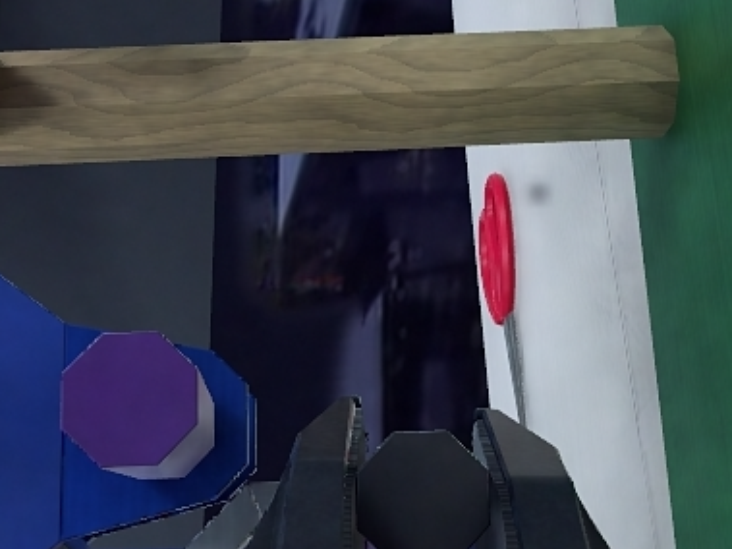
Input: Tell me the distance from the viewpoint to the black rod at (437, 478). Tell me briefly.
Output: The depth is 10.7 centimetres.
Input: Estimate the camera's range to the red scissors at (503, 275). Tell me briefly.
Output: I'd say 54.2 centimetres.
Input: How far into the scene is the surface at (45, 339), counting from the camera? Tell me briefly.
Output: That's 15.5 centimetres.
